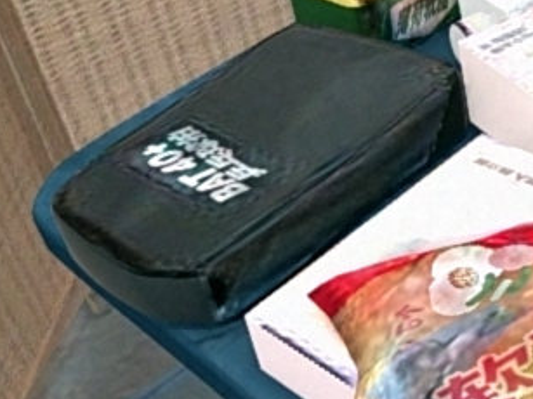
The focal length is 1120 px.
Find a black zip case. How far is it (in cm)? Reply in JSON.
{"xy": [216, 172], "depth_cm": 54.2}
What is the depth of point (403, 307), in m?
0.43
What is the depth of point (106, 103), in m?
1.57
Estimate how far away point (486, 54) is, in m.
0.56
